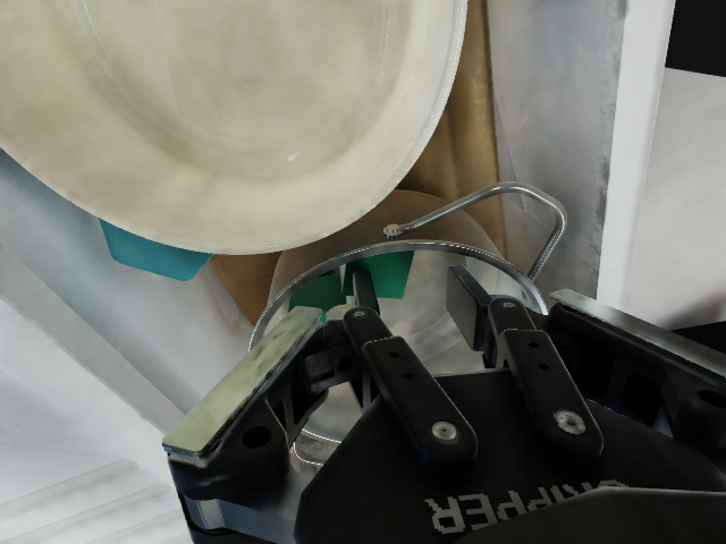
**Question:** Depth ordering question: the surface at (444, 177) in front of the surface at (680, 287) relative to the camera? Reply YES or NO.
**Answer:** YES.

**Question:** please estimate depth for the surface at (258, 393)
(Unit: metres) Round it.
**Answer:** 0.09 m.

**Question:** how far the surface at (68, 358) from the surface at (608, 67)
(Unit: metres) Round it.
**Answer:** 0.15 m.

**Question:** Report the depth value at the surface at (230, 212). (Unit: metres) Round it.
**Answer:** 0.14 m.

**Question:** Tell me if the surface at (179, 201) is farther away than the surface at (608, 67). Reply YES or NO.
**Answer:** YES.

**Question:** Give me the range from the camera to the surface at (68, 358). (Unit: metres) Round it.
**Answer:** 0.09 m.

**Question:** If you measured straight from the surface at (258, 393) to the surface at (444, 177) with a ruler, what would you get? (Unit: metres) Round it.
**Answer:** 0.13 m.

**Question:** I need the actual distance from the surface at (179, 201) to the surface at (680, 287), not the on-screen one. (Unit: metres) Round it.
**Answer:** 1.31 m.

